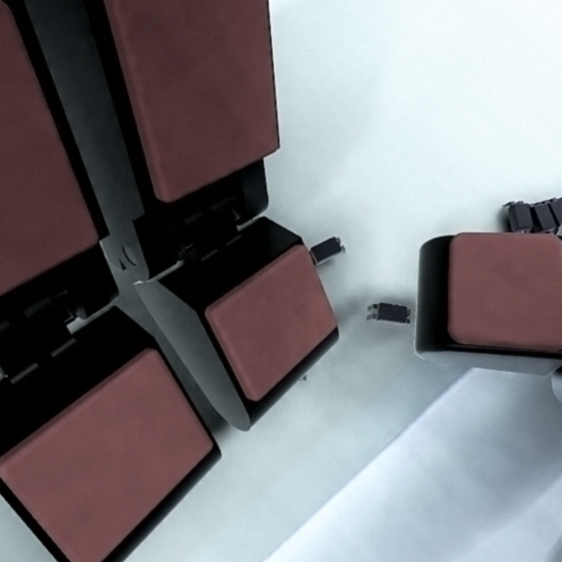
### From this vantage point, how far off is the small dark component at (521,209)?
Estimated at 12.1 cm.

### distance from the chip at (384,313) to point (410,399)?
The distance is about 2.3 cm.

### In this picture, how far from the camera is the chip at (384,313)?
Roughly 11.4 cm from the viewpoint.

